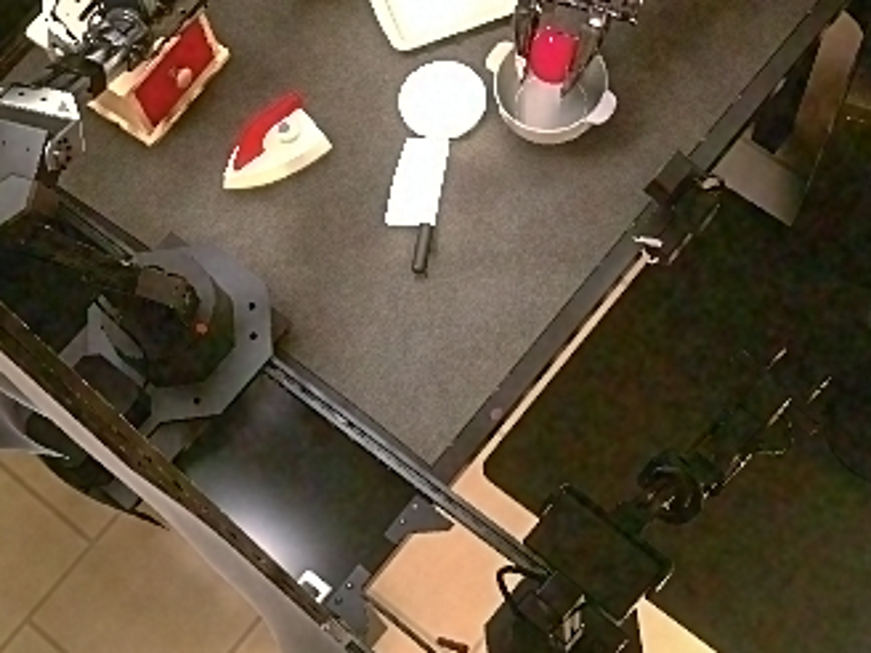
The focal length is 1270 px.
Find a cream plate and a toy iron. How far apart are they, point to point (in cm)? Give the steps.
Cream plate: pixel (452, 91), depth ≈ 147.0 cm
Toy iron: pixel (250, 165), depth ≈ 144.5 cm
Difference across the image ≈ 24.8 cm
Depth difference = 147.0 - 144.5 = 2.5 cm
Distance = sqrt(difference across the image^2 + depth difference^2) = sqrt(24.8^2 + 2.5^2) = 24.9 cm
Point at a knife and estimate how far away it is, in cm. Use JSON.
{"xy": [420, 155], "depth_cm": 145.3}
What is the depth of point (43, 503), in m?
2.201
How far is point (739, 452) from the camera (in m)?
1.113
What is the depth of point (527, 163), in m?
1.440
